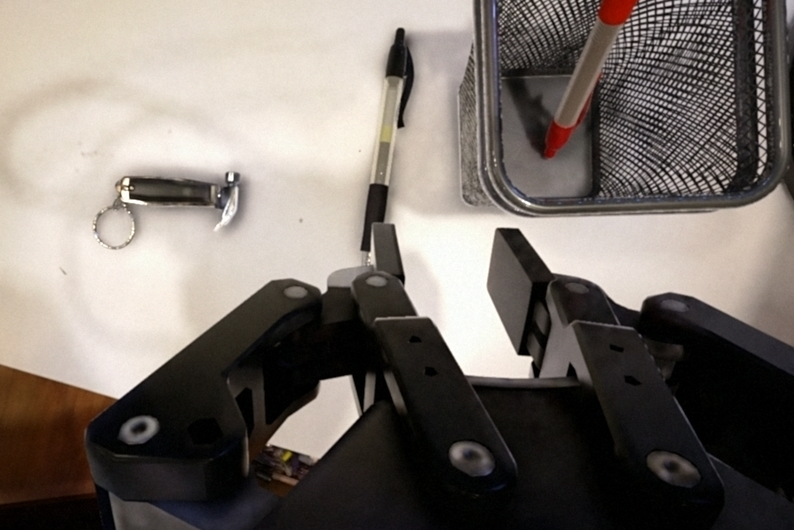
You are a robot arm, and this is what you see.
gripper tip distance to the pen seen at (376, 193) - 13.3 centimetres
the red grey pen seen at (618, 6) side relative to gripper (left/right) - right
left/right shift for pixel (38, 207) - left: 21.2 centimetres
